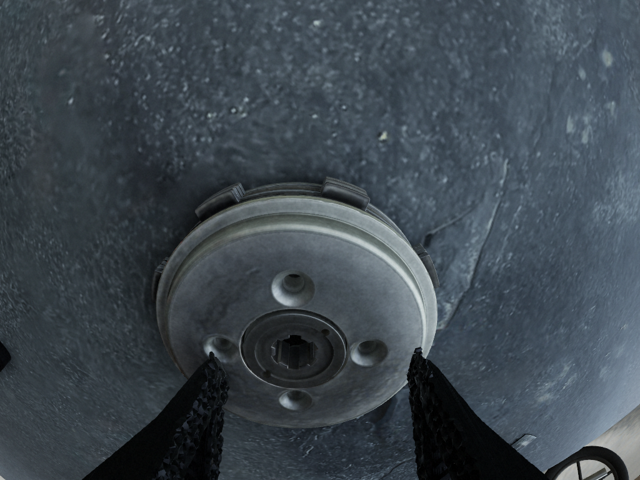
1. distance gripper fingertips→point (51, 375), in inches?
8.2
2. Along the gripper's pointing direction, how far is the fingertip plane from the silver pressure plate @ (202, 288), in inches?
0.5
3. aim check on point (184, 137), tolerance 1.6 inches
Write 1 for yes and 0 for no.
0
4. With respect to the gripper, is the silver pressure plate @ (202, 288) located on the left or on the right?
left
5. In the direction the gripper is pointing, how far off is point (184, 137), in inches?
2.1
6. What's the distance from the claw tips to point (492, 254), in inches?
3.6
